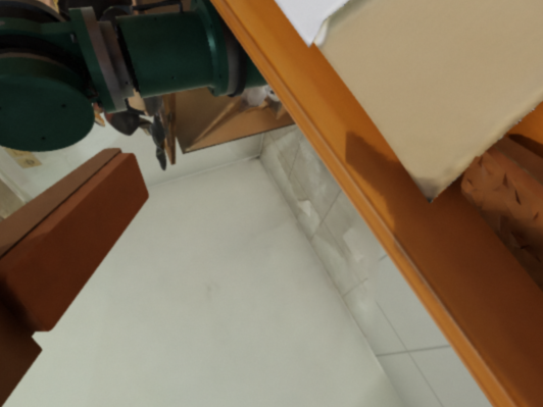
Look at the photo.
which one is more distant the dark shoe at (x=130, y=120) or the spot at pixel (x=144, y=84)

The dark shoe at (x=130, y=120).

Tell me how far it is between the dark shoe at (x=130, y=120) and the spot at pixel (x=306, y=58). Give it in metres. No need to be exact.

Around 1.19 m.

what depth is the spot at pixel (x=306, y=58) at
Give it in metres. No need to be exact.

Around 0.13 m.

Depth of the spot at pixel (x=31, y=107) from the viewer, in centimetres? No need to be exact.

Around 31 cm.

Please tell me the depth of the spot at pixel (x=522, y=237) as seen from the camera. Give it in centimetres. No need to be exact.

Around 5 cm.

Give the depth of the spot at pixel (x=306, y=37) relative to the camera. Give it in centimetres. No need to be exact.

Around 10 cm.

